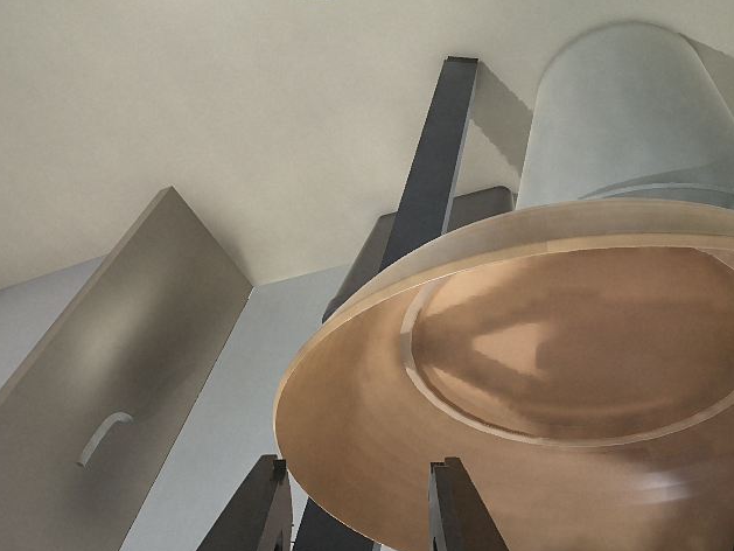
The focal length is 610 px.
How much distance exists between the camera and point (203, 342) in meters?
1.342

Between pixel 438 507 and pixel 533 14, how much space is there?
0.986m

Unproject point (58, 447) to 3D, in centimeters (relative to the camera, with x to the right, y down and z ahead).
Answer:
(-50.5, 28.2, 101.3)

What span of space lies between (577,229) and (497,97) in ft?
3.393

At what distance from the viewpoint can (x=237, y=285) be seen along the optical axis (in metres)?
1.478

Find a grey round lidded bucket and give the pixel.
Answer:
(595, 88)

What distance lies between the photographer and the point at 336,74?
42.78 inches

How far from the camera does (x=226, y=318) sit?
1422 mm

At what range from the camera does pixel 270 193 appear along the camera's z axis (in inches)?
51.60

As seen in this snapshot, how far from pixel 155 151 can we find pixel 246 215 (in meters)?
0.230

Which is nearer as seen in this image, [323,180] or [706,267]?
[706,267]

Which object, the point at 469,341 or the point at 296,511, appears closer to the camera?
the point at 469,341

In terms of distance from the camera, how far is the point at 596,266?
0.394 feet

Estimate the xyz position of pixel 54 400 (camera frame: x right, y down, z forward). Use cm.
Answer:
(-51.7, 20.8, 102.2)

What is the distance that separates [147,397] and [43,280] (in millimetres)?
685

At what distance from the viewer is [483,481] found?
0.166 m

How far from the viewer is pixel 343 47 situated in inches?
41.32

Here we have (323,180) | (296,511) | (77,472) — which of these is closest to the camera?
(296,511)
